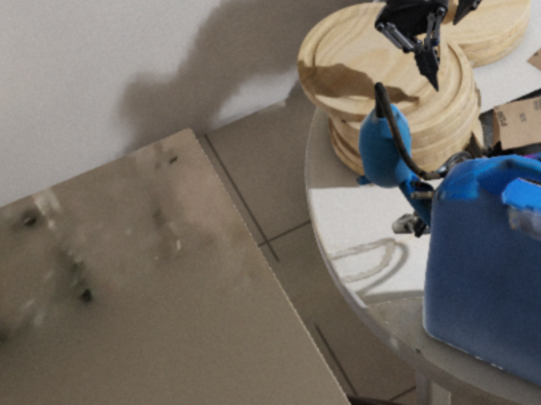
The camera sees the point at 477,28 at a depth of 59.1 in.
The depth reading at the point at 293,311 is 31.3 in.
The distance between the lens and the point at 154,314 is 32.0 in.
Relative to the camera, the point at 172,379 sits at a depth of 30.6 in.
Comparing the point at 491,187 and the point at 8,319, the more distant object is the point at 491,187.
